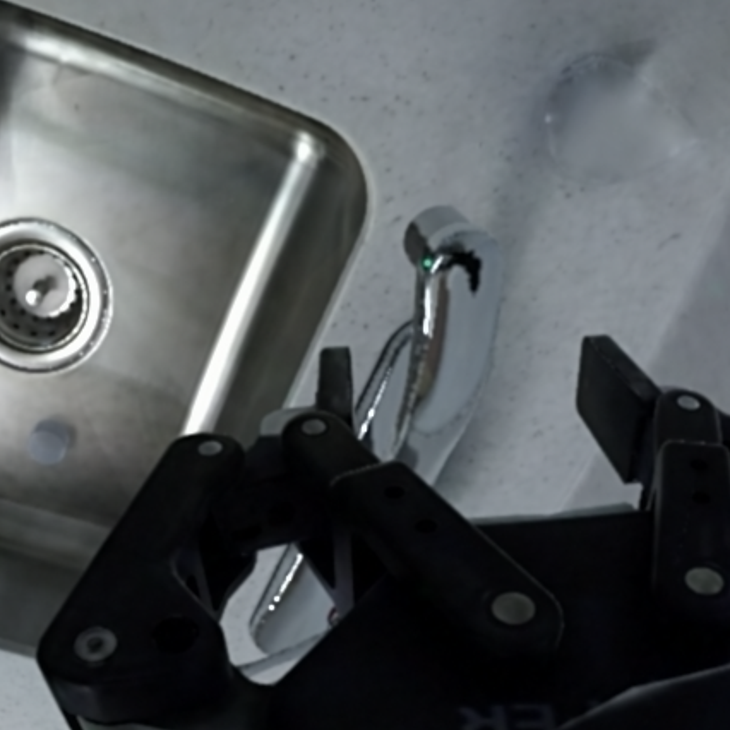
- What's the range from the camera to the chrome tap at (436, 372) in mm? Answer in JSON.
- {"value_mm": 201}
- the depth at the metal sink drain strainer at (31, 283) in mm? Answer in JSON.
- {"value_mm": 471}
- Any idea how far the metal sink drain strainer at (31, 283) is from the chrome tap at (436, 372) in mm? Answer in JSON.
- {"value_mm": 387}
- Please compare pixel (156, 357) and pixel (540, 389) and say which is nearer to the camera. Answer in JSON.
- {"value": "pixel (540, 389)"}
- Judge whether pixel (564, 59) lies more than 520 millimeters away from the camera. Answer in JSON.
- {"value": false}
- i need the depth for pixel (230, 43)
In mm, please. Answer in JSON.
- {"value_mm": 275}
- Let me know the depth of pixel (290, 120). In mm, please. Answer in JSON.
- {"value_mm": 429}
